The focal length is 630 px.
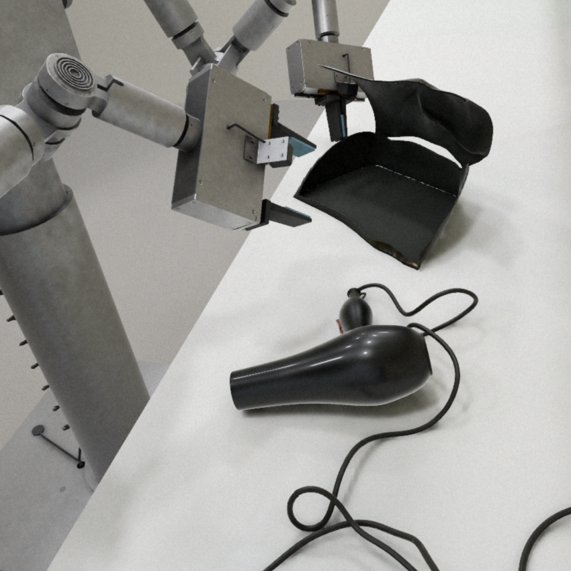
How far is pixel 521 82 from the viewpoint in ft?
4.42

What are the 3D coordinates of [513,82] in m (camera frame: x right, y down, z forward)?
(0.487, -0.435, 1.354)

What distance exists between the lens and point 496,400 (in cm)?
68.8

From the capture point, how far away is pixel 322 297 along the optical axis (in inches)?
34.07

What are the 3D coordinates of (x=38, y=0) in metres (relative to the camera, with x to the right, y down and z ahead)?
(-0.331, -0.382, 0.819)

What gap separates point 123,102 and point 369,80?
17.88 inches

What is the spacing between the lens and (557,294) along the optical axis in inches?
31.77

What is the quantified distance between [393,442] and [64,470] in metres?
0.89

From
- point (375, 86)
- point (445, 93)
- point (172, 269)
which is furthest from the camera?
point (172, 269)

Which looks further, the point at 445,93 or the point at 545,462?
the point at 445,93

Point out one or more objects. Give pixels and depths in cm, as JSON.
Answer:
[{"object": "black bag", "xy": [391, 219], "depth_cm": 99.2}]

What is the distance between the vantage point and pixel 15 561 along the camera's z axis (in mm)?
1163

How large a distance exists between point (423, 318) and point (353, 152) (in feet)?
1.36

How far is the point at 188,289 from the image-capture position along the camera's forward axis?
2458 mm

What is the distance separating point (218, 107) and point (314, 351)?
0.907 ft

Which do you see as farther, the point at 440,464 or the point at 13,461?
the point at 13,461

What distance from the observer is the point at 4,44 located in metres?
0.77

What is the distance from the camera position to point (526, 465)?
0.62m
